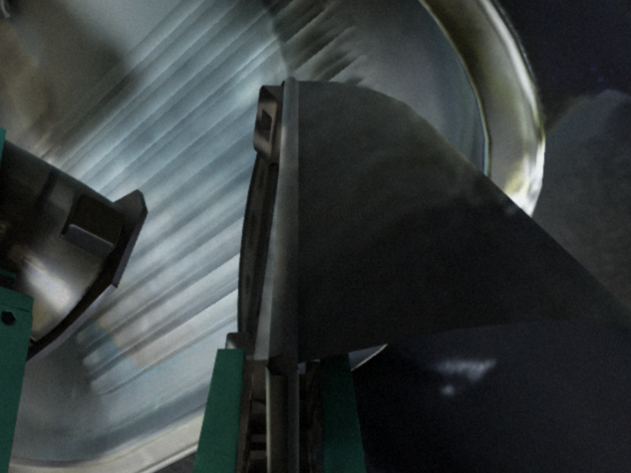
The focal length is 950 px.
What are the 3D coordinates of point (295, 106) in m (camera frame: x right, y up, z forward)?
(-0.004, 0.028, 0.203)

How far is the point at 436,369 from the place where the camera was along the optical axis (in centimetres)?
25.5

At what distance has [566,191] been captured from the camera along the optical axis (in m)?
0.350

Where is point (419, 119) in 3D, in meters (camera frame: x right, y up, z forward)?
(0.025, 0.028, 0.228)

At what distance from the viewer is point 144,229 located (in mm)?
528

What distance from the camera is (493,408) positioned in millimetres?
236

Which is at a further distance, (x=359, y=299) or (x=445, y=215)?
(x=445, y=215)

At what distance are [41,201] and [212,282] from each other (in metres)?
0.129

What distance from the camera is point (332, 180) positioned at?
0.164m

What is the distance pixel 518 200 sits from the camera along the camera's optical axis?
14.00 inches

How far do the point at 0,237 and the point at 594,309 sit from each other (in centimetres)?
28.6

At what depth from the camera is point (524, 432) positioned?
22.6 cm

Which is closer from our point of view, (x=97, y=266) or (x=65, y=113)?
(x=97, y=266)

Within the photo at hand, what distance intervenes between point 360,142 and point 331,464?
0.084 m

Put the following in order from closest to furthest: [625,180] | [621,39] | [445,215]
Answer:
1. [445,215]
2. [621,39]
3. [625,180]

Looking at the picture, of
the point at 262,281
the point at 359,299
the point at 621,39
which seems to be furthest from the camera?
the point at 621,39

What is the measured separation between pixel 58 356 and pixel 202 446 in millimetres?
484

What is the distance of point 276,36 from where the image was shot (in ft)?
1.524

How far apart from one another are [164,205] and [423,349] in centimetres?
28.4

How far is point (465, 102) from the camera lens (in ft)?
1.264

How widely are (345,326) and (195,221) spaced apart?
39.3 centimetres

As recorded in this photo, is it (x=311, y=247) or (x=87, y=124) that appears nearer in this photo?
(x=311, y=247)

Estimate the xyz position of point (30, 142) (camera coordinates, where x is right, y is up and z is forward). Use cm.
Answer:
(-18.0, 5.9, 59.9)
